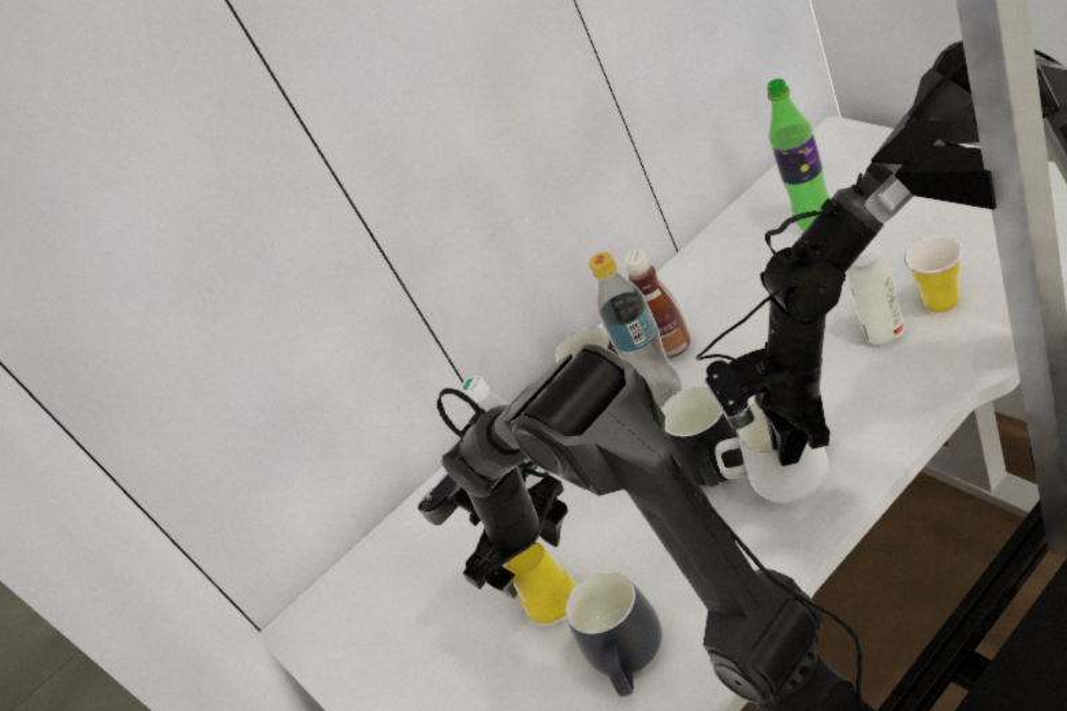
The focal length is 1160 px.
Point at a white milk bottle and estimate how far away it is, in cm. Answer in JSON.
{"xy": [876, 323], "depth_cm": 146.9}
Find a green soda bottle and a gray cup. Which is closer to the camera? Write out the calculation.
Green soda bottle: at (794, 175), depth ≈ 163.8 cm
Gray cup: at (620, 637), depth ≈ 120.4 cm
Depths: 120.4 < 163.8
Closer: gray cup
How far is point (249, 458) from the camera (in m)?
1.399
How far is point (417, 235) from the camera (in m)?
1.464
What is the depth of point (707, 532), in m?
0.934
